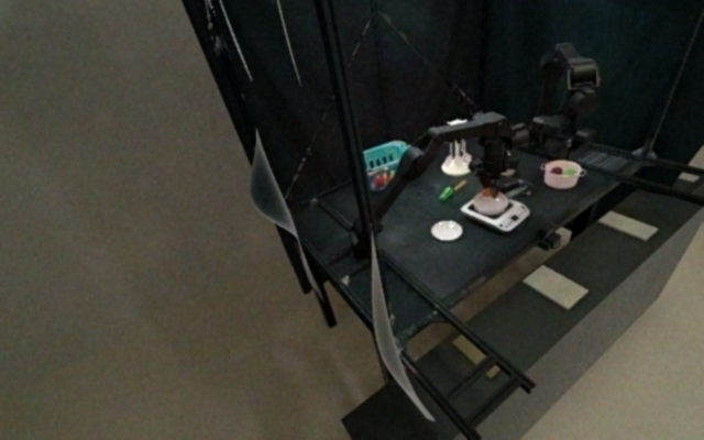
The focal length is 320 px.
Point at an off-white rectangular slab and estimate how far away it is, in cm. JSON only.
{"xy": [559, 289], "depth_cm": 98.6}
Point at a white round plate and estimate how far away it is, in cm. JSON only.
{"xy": [440, 230], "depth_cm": 111.2}
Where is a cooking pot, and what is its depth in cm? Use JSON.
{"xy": [571, 182], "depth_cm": 114.7}
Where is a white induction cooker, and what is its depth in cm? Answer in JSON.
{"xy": [517, 211], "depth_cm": 107.4}
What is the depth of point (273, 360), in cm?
169.6
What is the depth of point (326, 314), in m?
1.708
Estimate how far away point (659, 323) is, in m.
1.477
